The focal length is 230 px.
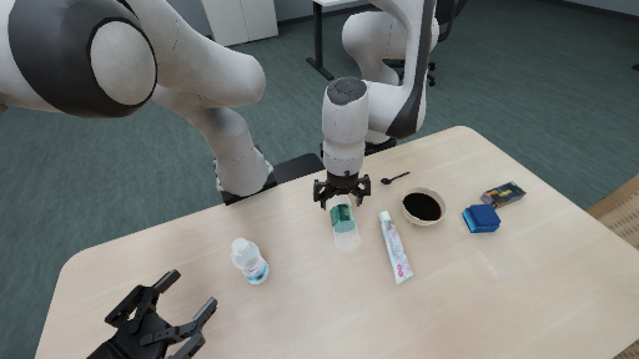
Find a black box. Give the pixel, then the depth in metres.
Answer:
(508, 193), 0.688 metres

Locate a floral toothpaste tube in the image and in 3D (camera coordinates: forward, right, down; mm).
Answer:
(397, 263), at (584, 194, 210)

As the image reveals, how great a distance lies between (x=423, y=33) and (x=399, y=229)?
47.4 cm

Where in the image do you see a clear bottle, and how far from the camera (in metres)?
(343,243), 0.578 metres

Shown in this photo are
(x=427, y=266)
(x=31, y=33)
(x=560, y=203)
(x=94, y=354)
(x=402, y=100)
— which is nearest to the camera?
(x=31, y=33)

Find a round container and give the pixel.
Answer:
[418, 211]

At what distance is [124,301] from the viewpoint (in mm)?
366

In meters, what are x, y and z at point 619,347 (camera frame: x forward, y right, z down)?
(0.474, 0.607, 0.339)

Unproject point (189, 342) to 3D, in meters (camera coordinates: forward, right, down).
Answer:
(0.331, -0.184, 0.230)

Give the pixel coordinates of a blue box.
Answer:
(479, 218)

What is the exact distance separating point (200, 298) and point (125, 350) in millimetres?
243

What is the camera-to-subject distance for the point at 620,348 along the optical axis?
473 millimetres

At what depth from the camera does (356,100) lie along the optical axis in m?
0.384

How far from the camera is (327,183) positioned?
56.1 cm

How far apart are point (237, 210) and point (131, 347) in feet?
1.368

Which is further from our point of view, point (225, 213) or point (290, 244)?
point (225, 213)

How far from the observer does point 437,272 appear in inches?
22.83

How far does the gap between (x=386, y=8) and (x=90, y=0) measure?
376 millimetres

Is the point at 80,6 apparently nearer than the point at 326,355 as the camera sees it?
Yes

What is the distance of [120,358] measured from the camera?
11.77 inches

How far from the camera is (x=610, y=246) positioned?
1.996 feet

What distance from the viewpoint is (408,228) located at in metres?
0.659
